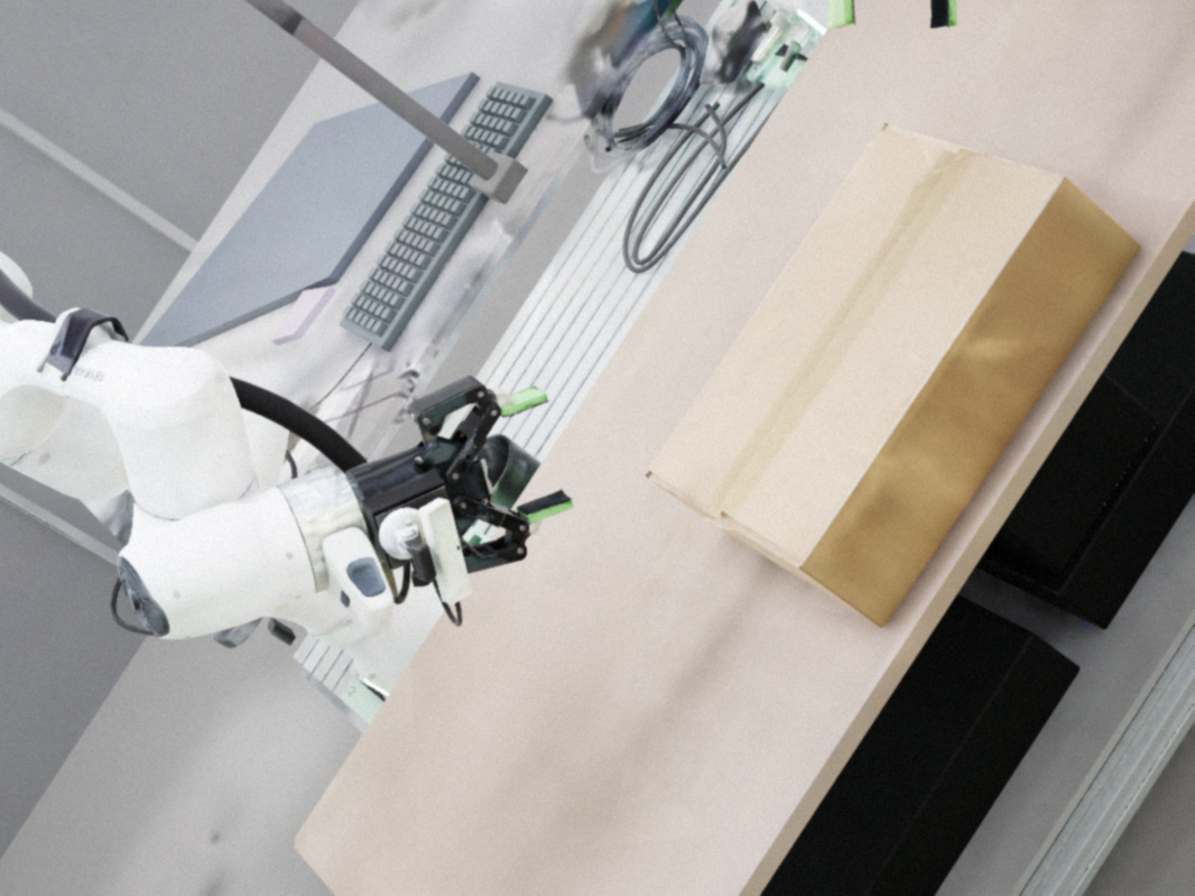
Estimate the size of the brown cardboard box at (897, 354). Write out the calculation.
Actual size ≈ 35.6 cm
Endpoints: (761, 555), (1026, 165)
Apparent size = √((1026 - 761)² + (555 - 165)²) = 472 px
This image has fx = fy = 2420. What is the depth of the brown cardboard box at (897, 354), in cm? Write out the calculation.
Depth = focal length × actual size / apparent size = 2420 × 35.6 / 472 = 182.5 cm
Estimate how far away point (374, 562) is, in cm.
179.8
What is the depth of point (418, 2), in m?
3.34
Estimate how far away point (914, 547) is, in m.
1.83
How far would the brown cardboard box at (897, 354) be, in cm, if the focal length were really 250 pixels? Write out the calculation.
Depth = focal length × actual size / apparent size = 250 × 35.6 / 472 = 18.9 cm
